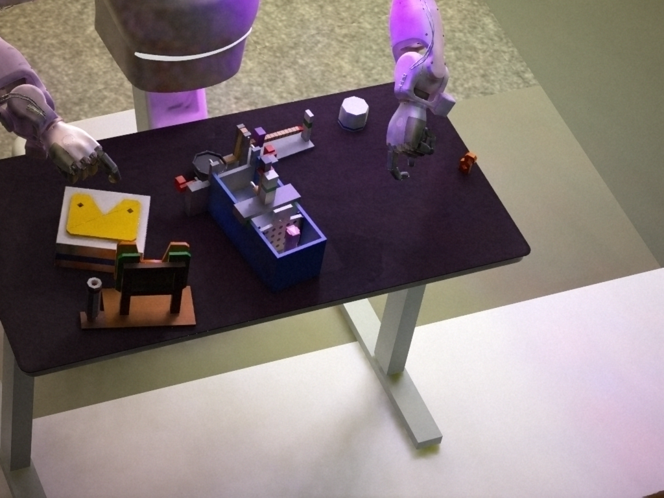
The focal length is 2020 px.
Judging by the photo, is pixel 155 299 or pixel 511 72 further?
pixel 511 72

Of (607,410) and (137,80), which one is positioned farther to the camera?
(607,410)

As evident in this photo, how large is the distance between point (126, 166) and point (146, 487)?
831 millimetres

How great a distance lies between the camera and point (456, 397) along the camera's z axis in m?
5.23

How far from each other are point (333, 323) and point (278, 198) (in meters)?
1.00

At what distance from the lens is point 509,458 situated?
5.12m

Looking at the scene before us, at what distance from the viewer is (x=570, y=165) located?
5873mm

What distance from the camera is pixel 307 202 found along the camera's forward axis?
457.9cm

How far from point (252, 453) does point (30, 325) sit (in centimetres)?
96.3

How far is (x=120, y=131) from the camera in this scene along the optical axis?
5383mm

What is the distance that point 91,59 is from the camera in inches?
231.25

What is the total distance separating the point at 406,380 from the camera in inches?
204.61

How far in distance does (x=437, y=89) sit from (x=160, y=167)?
66.4cm

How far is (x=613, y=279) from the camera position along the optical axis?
559.8 centimetres

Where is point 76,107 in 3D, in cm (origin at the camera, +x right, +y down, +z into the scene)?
(-72.4, -40.2, 573.4)

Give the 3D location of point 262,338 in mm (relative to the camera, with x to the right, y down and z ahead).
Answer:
(-182, 234, 5268)

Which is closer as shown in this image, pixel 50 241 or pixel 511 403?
pixel 50 241
